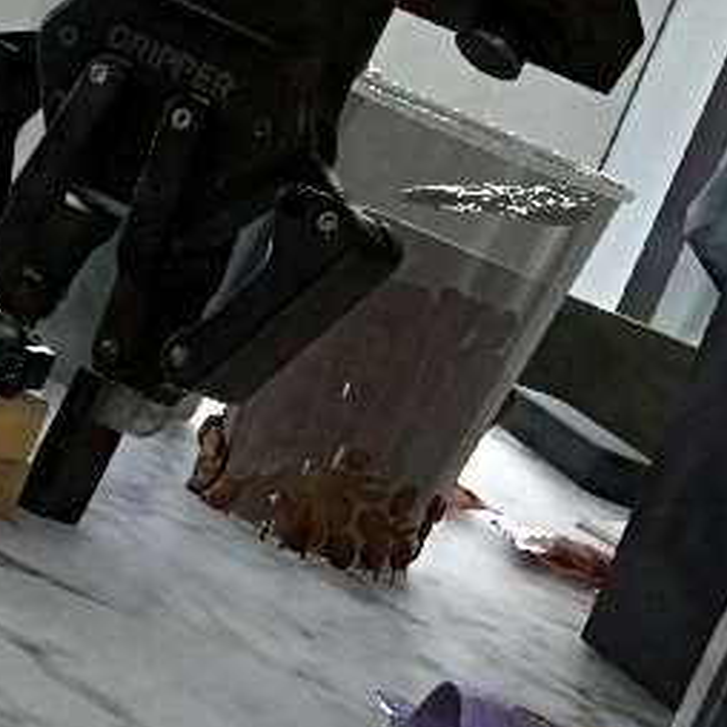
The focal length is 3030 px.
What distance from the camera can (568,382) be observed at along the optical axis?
5.140ft

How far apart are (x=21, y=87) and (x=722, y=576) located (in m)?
0.227

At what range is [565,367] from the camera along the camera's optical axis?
1565 mm

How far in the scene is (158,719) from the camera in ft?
1.988

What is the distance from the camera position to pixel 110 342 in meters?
0.720

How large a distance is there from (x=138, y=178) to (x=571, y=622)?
23.2 centimetres

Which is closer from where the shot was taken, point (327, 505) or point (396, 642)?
point (396, 642)

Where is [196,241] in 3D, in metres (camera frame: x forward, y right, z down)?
(0.731, -0.041, -0.029)

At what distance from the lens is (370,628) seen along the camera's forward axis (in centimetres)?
76.9

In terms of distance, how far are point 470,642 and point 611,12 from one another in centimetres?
16.9

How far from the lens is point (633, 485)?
1.147 meters

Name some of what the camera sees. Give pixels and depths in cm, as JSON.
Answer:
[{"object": "translucent grey cup", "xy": [442, 170], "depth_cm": 79.4}]

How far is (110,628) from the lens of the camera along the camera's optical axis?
660mm

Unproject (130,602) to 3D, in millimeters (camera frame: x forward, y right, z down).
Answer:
(690, -53, 55)

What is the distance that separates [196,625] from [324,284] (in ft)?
0.277

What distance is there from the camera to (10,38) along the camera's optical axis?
759 millimetres
